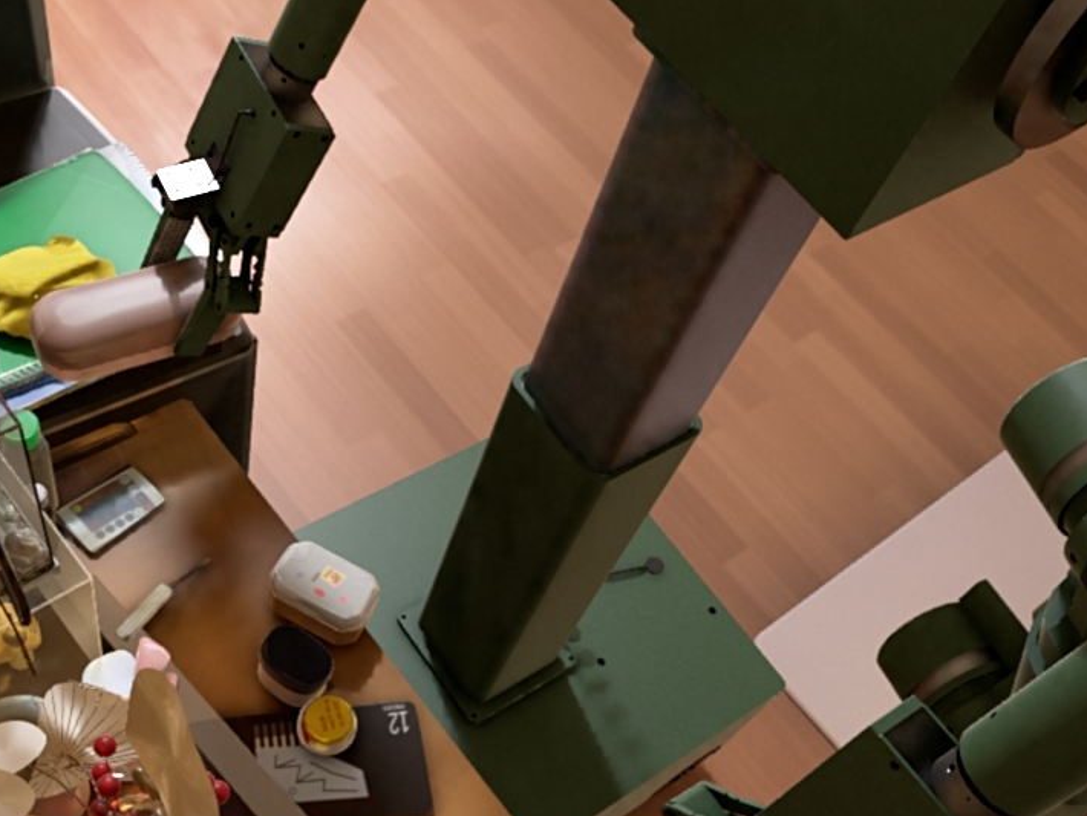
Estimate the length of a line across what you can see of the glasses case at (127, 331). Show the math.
Physical size ≈ 6.9 cm
Edges: (113, 277), (136, 365)
Apparent size = √((136 − 113)² + (365 − 277)²) = 91 px
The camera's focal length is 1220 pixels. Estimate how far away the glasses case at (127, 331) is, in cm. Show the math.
Distance = focal length × physical size / apparent size = 1220 × 6.9 / 91 = 92.5 cm
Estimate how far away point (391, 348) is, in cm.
227.6
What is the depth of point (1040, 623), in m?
0.543
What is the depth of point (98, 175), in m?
1.144
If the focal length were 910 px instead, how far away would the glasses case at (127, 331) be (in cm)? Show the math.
Distance = focal length × physical size / apparent size = 910 × 6.9 / 91 = 69.0 cm
